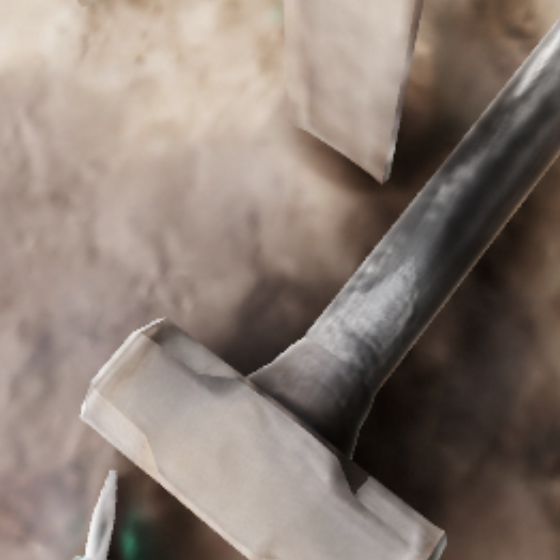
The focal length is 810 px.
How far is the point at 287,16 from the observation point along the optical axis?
224 millimetres

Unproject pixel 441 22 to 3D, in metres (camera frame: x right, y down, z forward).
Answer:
(0.062, -0.099, 0.320)

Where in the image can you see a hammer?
(221, 426)

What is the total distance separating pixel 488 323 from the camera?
0.255 meters

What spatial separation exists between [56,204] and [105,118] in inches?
1.42

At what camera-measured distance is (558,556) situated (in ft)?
0.739

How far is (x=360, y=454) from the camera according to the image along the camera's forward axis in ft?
0.798

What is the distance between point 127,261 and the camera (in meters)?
0.271

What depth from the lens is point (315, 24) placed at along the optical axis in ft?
0.719

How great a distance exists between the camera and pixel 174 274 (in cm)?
26.7

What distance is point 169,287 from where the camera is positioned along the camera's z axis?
0.266 metres

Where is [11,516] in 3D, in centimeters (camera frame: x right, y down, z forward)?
(-8.3, 7.3, 24.3)
